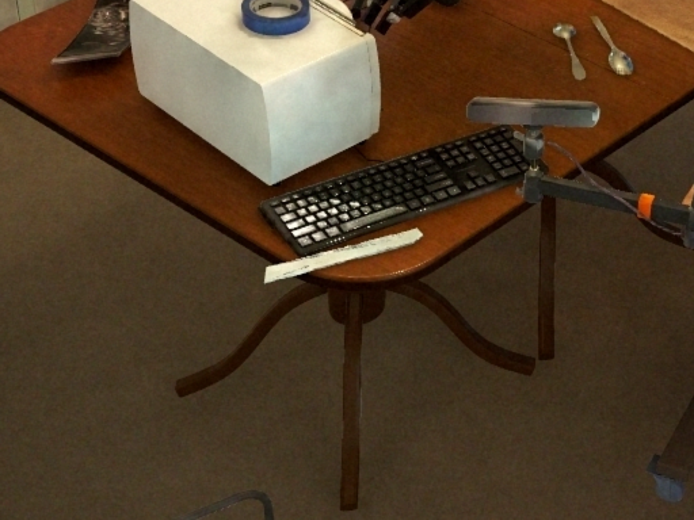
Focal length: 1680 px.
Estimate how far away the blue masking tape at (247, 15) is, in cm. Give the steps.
Real size ≈ 10.8 cm
Edge pixels: (241, 12), (310, 12)
Apparent size = 310 - 241 = 69 px
Distance from the camera = focal length * real size / apparent size = 1680 * 10.8 / 69 = 263.0 cm
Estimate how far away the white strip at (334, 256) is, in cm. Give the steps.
Real size ≈ 24.9 cm
Edge pixels: (265, 275), (422, 234)
Apparent size = sqrt((422 - 265)^2 + (275 - 234)^2) = 162 px
Distance from the camera = focal length * real size / apparent size = 1680 * 24.9 / 162 = 258.2 cm
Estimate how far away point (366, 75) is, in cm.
264.9
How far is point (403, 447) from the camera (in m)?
3.304
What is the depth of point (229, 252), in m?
3.776
